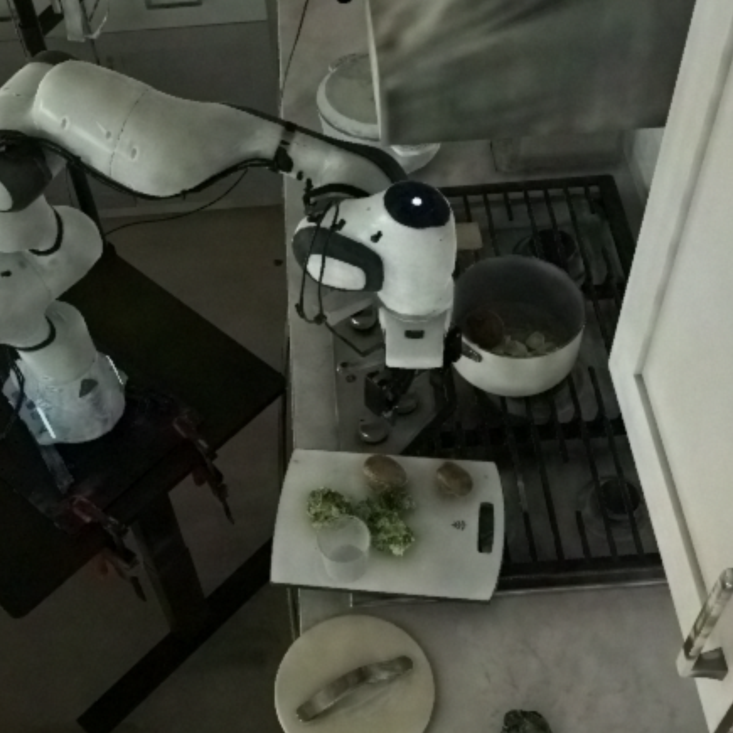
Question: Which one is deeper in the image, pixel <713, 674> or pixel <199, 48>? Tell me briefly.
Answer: Pixel <199, 48>, I'd say.

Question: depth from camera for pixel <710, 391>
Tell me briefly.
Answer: 0.74m.

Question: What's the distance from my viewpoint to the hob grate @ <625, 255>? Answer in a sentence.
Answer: It's about 1.73m away.

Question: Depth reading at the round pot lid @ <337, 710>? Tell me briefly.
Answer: Depth: 1.31m.

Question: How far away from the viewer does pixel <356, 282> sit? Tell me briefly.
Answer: About 1.14m.

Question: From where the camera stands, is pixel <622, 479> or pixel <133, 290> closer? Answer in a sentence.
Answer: Pixel <622, 479> is the nearer one.

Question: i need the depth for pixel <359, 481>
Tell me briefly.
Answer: Somewhere near 1.46m.

